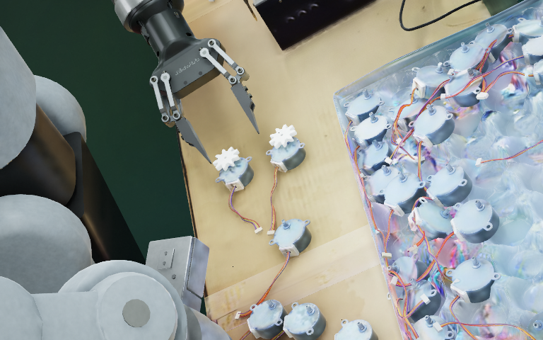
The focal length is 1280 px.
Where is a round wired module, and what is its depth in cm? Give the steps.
Position in the image: (300, 235)
Endpoints: (282, 253), (302, 221)
Span in pixels = sqrt((302 - 282)^2 + (253 - 221)^2) = 38 px
Physical span: about 4.1 cm
Depth = focal length * physical span / span in pixels = 1280 * 4.1 / 38 = 138.1 cm
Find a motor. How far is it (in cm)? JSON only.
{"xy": [473, 59], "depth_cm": 129.6}
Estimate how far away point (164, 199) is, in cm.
282.4
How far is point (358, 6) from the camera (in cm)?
160.0
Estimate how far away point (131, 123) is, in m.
3.091
